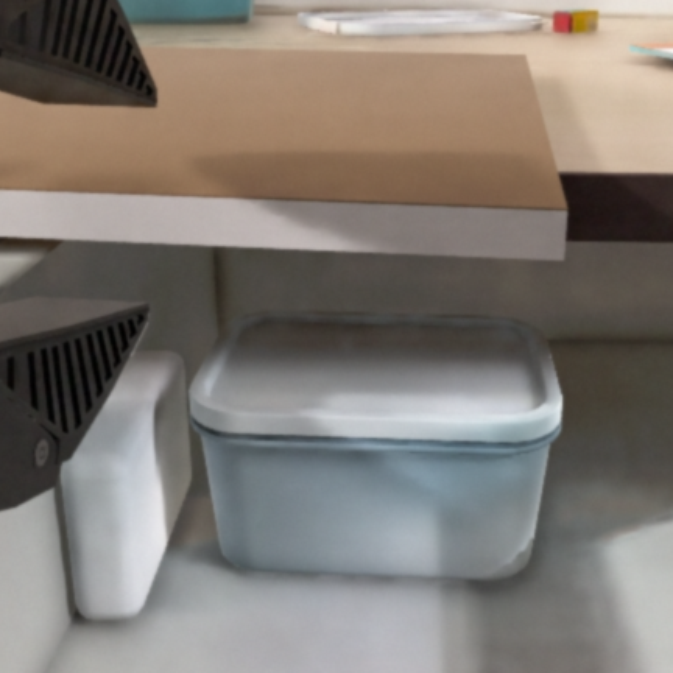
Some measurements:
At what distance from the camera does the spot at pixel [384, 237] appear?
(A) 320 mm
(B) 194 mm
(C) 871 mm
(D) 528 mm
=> B
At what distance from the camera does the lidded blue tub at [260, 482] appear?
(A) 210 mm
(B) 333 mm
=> B
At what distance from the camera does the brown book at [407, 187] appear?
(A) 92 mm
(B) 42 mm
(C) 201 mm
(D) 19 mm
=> C
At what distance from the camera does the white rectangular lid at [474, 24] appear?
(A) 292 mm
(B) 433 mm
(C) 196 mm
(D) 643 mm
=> D
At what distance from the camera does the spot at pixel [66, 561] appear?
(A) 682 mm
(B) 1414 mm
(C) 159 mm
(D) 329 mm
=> D
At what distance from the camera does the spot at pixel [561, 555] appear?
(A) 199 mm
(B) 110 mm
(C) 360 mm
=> C
